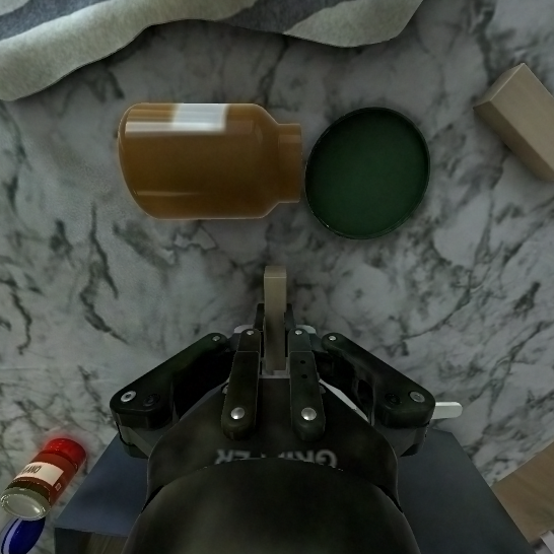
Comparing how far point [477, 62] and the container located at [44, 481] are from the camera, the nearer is point [477, 62].
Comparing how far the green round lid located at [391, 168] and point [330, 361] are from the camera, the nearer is point [330, 361].
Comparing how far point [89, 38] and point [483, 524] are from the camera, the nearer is point [89, 38].
